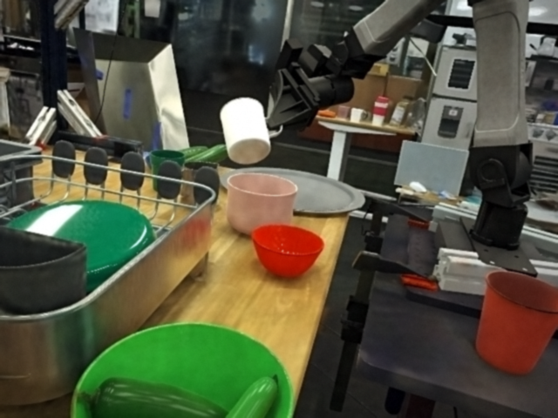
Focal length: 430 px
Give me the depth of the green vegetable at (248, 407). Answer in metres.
0.325 m.

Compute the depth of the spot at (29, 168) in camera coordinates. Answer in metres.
0.689 m.

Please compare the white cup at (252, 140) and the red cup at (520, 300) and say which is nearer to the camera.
The red cup.

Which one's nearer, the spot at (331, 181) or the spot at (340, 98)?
The spot at (340, 98).

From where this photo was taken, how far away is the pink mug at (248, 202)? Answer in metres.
0.726 m.

